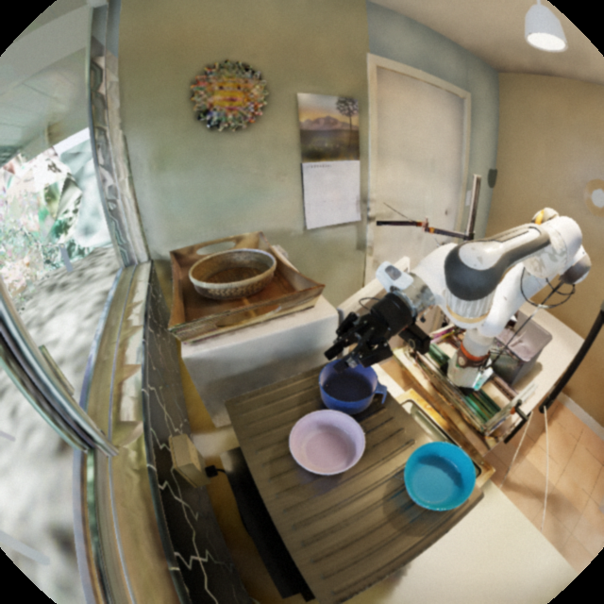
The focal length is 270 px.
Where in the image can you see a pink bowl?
[324,429]

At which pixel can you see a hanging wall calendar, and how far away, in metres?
[323, 159], 1.047 metres

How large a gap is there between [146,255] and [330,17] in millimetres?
1316

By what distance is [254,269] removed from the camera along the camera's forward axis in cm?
82.3

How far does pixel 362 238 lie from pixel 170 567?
143.9cm

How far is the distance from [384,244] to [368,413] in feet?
3.994

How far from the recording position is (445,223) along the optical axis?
164.6 centimetres

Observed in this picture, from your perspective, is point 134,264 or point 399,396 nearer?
point 399,396

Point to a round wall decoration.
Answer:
(219, 85)

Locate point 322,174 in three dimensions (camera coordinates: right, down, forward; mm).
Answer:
(89, -560, 1081)

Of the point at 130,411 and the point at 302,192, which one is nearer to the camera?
the point at 130,411

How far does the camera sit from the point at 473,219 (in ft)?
3.174

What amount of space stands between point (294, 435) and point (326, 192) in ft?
3.384

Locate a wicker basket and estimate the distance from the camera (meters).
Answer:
(224, 280), 0.772 meters

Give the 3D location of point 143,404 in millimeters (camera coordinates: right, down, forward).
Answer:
(-269, 174, 378)

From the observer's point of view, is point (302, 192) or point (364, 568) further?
point (302, 192)

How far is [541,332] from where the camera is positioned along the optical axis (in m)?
0.851

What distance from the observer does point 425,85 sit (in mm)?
1051

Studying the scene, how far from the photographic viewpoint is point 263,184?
3.318ft

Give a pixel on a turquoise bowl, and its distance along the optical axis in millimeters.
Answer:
(436, 470), 330 millimeters

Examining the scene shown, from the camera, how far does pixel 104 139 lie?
641mm

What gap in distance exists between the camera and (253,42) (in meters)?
0.674
